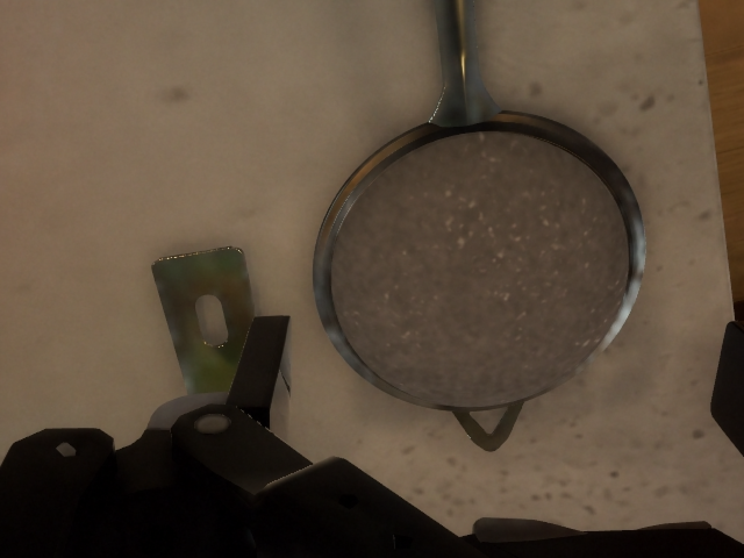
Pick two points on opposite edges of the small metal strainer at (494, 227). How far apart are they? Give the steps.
Actual span ≈ 7.3 cm
Edge pixels: (407, 401), (550, 119)
Apparent span = √((550 − 407)² + (401 − 119)²) = 316 px
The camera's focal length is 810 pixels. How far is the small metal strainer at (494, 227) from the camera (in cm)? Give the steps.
Distance = focal length × actual span / apparent span = 810 × 7.3 / 316 = 18.7 cm
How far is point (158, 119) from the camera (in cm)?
17.7
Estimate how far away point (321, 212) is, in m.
0.186
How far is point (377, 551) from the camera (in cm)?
8.4
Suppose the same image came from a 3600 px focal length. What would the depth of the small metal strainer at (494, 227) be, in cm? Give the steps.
Distance = focal length × actual span / apparent span = 3600 × 7.3 / 316 = 83.2 cm
